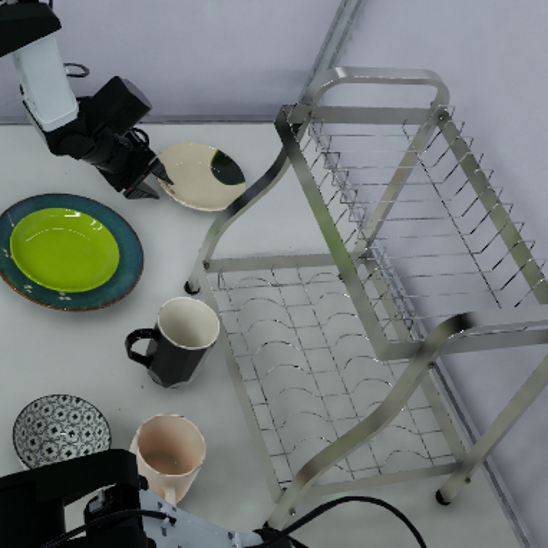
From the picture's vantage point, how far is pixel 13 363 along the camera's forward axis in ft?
4.603

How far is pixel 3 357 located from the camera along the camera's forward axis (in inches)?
55.27

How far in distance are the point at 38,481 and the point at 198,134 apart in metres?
1.049

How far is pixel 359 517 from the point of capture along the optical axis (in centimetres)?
141.9

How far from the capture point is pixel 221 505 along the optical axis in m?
1.367

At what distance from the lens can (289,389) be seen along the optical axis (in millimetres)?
1516

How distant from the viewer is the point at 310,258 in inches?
62.82

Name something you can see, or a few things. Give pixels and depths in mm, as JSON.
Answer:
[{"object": "large teal plate", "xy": [121, 281], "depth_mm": 1515}, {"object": "silver dish rack", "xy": [451, 342], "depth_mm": 1113}, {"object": "bright green plate", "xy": [76, 238], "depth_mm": 1547}]

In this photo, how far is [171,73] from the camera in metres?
1.790

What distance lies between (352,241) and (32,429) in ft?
2.117

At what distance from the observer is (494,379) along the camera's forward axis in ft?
5.117

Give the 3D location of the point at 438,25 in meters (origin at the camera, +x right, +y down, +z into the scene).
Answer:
(0.250, -0.378, 1.609)

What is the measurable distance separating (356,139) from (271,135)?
14.7cm

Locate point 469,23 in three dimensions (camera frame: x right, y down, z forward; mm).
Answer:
(285, -365, 1541)
